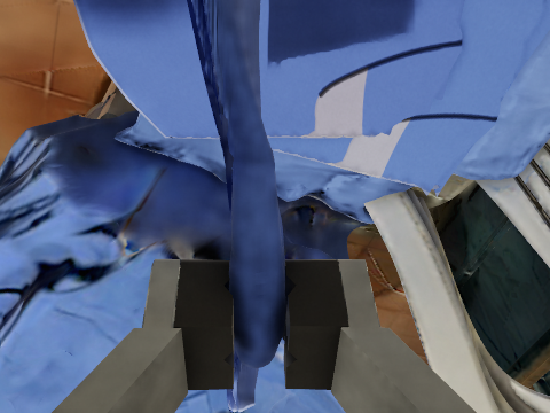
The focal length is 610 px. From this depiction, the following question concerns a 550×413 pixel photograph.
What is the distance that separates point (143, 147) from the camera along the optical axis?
2.214 feet

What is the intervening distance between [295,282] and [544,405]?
22.69 inches

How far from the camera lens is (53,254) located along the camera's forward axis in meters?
0.583

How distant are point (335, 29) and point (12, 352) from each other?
16.47 inches

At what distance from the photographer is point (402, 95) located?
58.3cm

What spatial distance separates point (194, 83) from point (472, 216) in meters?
0.665

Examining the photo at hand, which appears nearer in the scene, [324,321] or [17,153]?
[324,321]

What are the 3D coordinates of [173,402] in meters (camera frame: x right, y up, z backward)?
(-0.017, -0.033, -0.102)

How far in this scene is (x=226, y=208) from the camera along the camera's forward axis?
26.55 inches

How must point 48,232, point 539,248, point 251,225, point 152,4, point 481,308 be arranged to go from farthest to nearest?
point 481,308 > point 539,248 > point 48,232 > point 152,4 > point 251,225

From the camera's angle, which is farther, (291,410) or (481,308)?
(481,308)

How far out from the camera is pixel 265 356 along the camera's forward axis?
4.43 inches

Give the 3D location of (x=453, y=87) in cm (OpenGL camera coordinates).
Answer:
(16.8, 11.2, -58.3)

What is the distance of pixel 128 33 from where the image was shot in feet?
1.753

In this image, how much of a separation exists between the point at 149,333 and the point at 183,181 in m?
0.585

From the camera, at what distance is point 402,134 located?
0.615m

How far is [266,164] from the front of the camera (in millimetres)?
100
